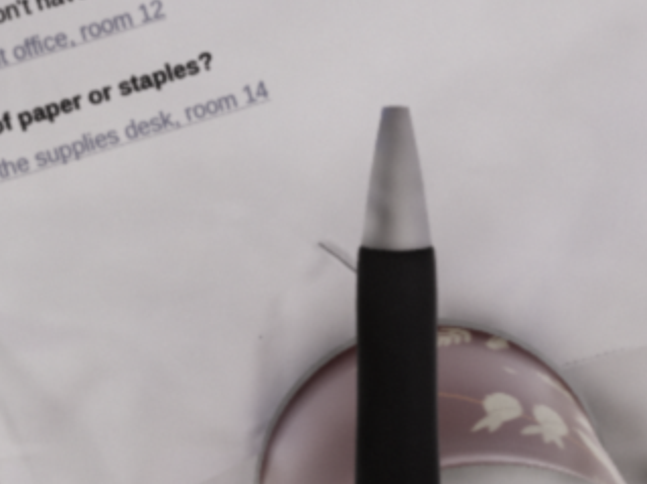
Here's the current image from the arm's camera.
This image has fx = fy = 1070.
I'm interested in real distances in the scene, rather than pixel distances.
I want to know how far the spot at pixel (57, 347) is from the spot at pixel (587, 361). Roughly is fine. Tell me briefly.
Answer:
The distance is about 13cm.
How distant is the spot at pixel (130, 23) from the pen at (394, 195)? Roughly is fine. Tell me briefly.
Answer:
roughly 15cm
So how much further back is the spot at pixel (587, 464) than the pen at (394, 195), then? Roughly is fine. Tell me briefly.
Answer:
Around 8cm deeper.
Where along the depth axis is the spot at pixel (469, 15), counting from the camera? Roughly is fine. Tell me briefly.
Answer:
26cm or so.
